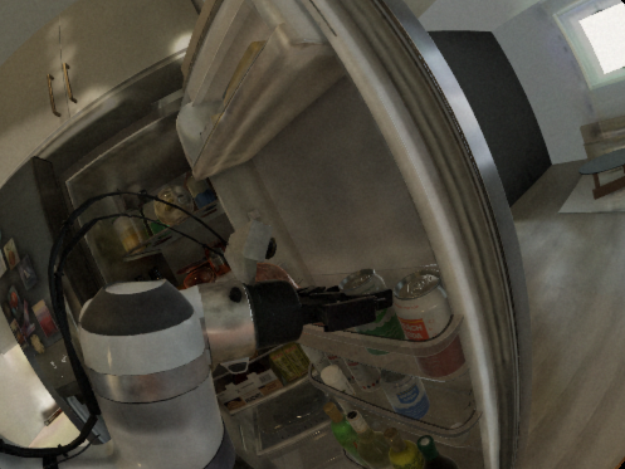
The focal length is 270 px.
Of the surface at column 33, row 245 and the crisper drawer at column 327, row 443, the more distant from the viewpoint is the crisper drawer at column 327, row 443.
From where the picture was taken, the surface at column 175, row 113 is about 60 cm away.
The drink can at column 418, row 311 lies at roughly 24 cm from the camera.
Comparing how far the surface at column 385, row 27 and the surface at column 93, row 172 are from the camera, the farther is the surface at column 93, row 172.
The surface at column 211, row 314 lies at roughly 23 cm from the camera.
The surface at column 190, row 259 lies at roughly 114 cm from the camera.
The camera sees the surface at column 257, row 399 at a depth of 84 cm.
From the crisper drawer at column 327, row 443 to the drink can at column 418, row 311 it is 93 cm.
